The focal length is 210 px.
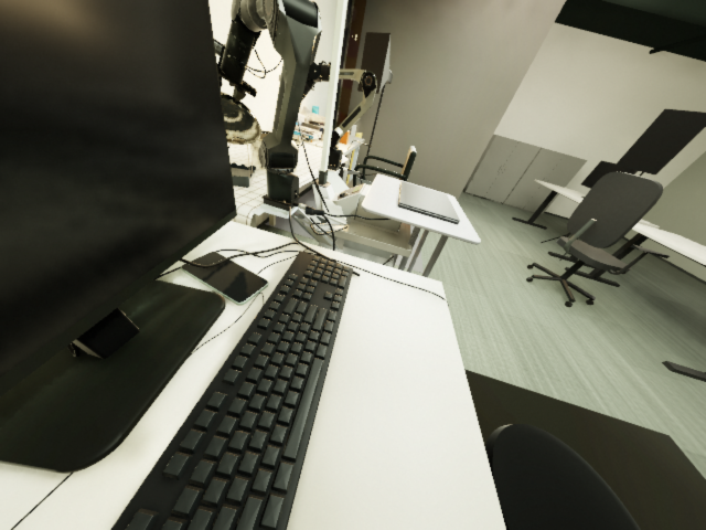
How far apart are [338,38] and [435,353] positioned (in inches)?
36.29

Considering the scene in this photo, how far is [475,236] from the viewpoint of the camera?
0.70 metres

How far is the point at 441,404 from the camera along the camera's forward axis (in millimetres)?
315

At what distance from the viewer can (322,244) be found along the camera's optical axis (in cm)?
93.1

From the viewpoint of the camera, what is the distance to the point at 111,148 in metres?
0.19

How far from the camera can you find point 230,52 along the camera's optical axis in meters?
0.56

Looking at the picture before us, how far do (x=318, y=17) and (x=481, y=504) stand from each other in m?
0.81

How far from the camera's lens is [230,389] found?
25.8 cm

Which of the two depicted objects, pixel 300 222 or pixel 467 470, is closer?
pixel 467 470

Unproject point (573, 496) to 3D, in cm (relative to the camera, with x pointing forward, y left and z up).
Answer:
(47.6, -50.6, -53.1)

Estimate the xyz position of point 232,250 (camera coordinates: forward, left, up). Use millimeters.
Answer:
(475, 277, 34)

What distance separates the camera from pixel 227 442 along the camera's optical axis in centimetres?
22.2

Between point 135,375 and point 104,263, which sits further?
point 135,375

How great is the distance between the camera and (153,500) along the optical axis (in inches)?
7.18

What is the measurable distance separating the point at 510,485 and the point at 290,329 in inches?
24.27

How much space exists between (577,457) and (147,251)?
1.03 metres

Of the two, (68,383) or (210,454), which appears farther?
(68,383)
